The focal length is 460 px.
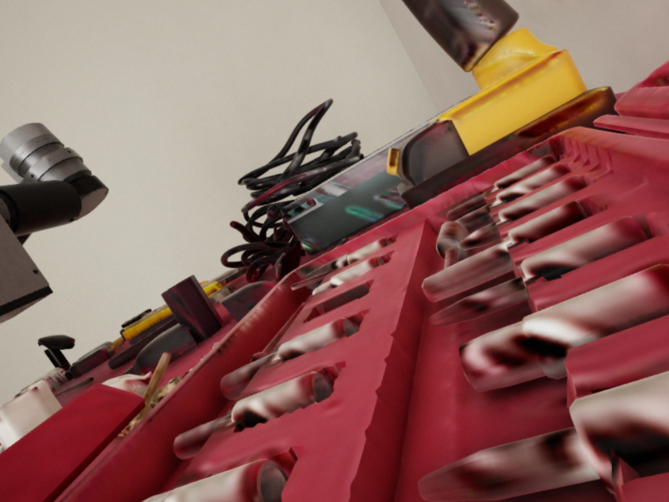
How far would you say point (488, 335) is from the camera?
0.062 m

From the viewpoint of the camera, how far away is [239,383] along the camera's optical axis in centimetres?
11.3

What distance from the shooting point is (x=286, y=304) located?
171 millimetres

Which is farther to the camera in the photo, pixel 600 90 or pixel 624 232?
pixel 600 90

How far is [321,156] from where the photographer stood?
0.386 m

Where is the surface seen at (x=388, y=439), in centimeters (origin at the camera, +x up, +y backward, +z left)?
(-2.5, -6.2, -0.7)

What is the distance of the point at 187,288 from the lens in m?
0.267

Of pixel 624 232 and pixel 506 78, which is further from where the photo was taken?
pixel 506 78

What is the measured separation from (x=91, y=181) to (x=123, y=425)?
1.358ft

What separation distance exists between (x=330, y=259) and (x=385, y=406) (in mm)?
118

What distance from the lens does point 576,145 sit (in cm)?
12.7

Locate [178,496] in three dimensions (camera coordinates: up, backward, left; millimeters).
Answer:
(-35, -67, 22)

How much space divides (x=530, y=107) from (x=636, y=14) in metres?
0.307

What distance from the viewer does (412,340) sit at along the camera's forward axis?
0.295 ft

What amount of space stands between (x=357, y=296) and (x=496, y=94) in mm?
116

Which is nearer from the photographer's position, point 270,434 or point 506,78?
point 270,434

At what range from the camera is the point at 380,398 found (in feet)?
0.222
